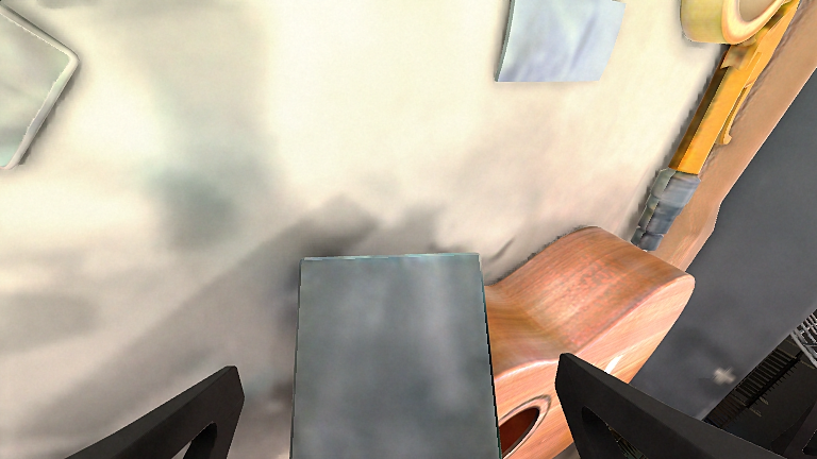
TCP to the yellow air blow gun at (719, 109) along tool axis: 16.9 cm
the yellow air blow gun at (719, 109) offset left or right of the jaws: right by 23.8 cm
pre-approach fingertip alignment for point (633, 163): right by 18.1 cm, up by 3.7 cm
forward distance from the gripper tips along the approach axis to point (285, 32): 3.1 cm
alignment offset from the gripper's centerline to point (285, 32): left by 3.2 cm, up by 9.8 cm
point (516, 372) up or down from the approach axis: down
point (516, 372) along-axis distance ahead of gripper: 3.2 cm
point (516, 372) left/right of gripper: right
